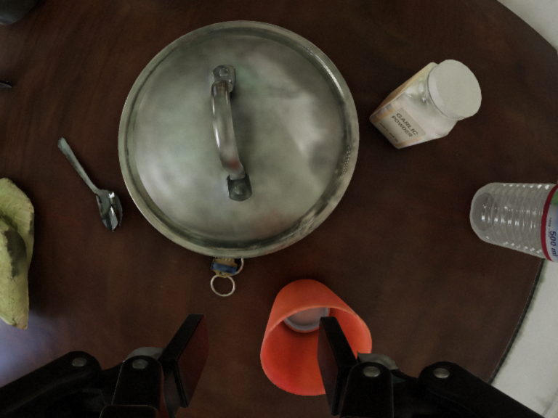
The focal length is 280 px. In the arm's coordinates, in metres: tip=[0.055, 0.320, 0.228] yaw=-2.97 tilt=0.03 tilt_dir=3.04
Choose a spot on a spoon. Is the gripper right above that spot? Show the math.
Spoon: pixel (115, 215)
Going straight down, the gripper lands at: (267, 254)
Error right in the picture ~ -0.143 m
Error up in the picture ~ 0.037 m
Picture right, in the arm's axes = (cos(yaw), sin(yaw)) = (cos(-2.97), sin(-2.97)) = (-0.985, -0.171)
Picture up, in the arm's axes = (-sin(yaw), cos(yaw)) = (0.171, -0.985)
Move = error right * picture right + error up * picture up = -0.143 * (-0.985, -0.171) + 0.037 * (0.171, -0.985) = (0.147, -0.012) m
New position = tip + move = (0.055, 0.320) + (0.147, -0.012) = (0.202, 0.308) m
Length of the move = sqrt(0.147**2 + (-0.012)**2) = 0.147 m
Lined up (within 0.02 m)? 0.147 >= 0.02, so no
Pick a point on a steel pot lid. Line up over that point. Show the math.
Steel pot lid: pixel (218, 161)
Going straight down, the gripper lands at: (267, 254)
Error right in the picture ~ -0.035 m
Error up in the picture ~ 0.079 m
Picture right, in the arm's axes = (cos(yaw), sin(yaw)) = (cos(-2.97), sin(-2.97)) = (-0.985, -0.171)
Picture up, in the arm's axes = (-sin(yaw), cos(yaw)) = (0.171, -0.985)
Move = error right * picture right + error up * picture up = -0.035 * (-0.985, -0.171) + 0.079 * (0.171, -0.985) = (0.048, -0.072) m
New position = tip + move = (0.055, 0.320) + (0.048, -0.072) = (0.103, 0.248) m
Length of the move = sqrt(0.048**2 + (-0.072)**2) = 0.087 m
Lined up before the move (within 0.02 m)? 0.087 >= 0.02, so no
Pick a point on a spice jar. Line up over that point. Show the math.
Spice jar: pixel (423, 110)
Going straight down, the gripper lands at: (267, 254)
Error right in the picture ~ 0.105 m
Error up in the picture ~ 0.112 m
Picture right, in the arm's axes = (cos(yaw), sin(yaw)) = (cos(-2.97), sin(-2.97)) = (-0.985, -0.171)
Picture up, in the arm's axes = (-sin(yaw), cos(yaw)) = (0.171, -0.985)
Move = error right * picture right + error up * picture up = 0.105 * (-0.985, -0.171) + 0.112 * (0.171, -0.985) = (-0.084, -0.128) m
New position = tip + move = (0.055, 0.320) + (-0.084, -0.128) = (-0.029, 0.192) m
Length of the move = sqrt((-0.084)**2 + (-0.128)**2) = 0.153 m
Lined up before the move (within 0.02 m)? 0.153 >= 0.02, so no
